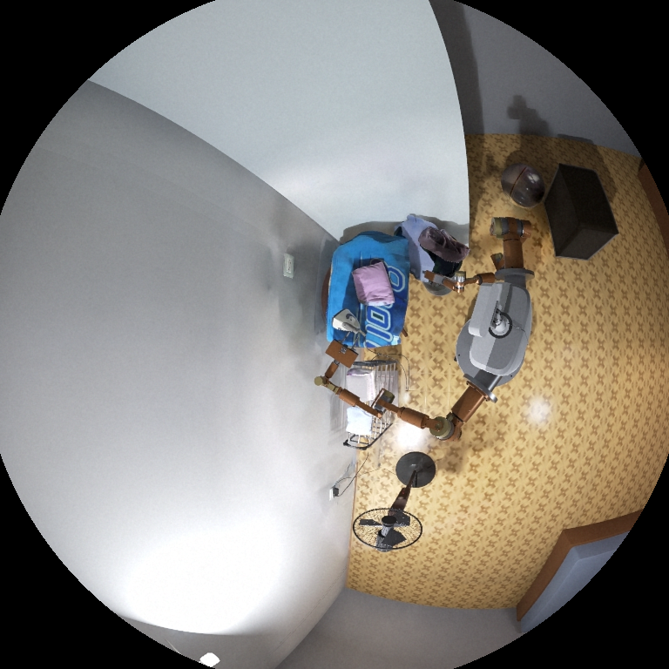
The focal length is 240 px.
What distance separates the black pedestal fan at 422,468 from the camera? approximately 6 feet
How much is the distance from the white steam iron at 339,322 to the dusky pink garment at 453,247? approximately 3 feet
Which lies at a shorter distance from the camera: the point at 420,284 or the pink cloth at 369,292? the pink cloth at 369,292
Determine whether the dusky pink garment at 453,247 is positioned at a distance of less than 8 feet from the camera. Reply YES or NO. YES
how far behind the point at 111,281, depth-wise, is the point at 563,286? approximately 3 feet
